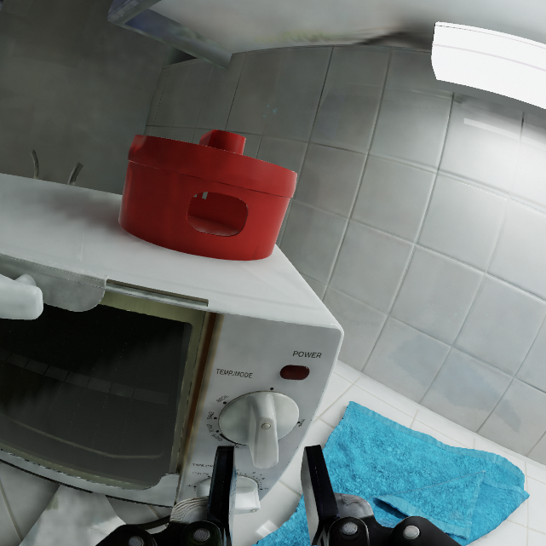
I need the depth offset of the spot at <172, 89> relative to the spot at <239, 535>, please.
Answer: 20.6 inches
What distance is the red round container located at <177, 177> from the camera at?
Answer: 5.8 inches
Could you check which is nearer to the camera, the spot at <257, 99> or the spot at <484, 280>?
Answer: the spot at <484, 280>
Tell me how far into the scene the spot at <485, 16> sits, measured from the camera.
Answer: 7.4 inches
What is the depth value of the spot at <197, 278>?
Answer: 5.3 inches
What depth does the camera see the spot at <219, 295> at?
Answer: 4.9 inches
